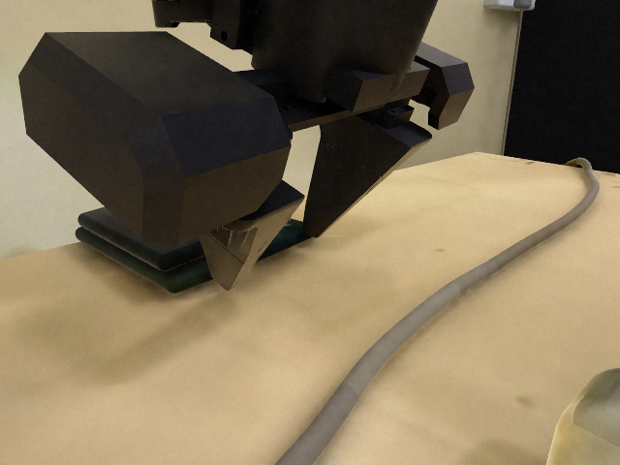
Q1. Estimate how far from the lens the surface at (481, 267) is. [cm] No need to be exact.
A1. approx. 20 cm

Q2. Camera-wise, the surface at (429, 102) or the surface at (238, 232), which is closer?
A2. the surface at (238, 232)

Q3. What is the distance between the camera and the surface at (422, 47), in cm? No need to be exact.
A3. approx. 21 cm

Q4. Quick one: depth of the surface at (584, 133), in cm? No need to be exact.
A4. approx. 94 cm

